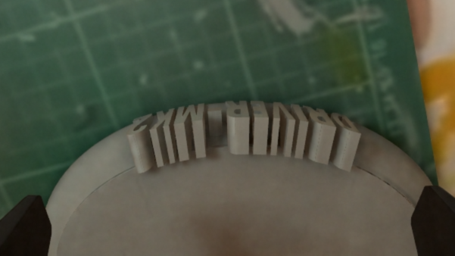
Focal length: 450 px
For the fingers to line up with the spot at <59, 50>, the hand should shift 6 cm left.
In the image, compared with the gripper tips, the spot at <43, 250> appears lower.
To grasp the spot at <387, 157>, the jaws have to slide right.
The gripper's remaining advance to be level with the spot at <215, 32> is 6 cm.
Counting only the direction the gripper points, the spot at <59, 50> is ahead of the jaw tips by 6 cm.
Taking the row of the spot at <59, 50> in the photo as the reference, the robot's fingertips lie below it.
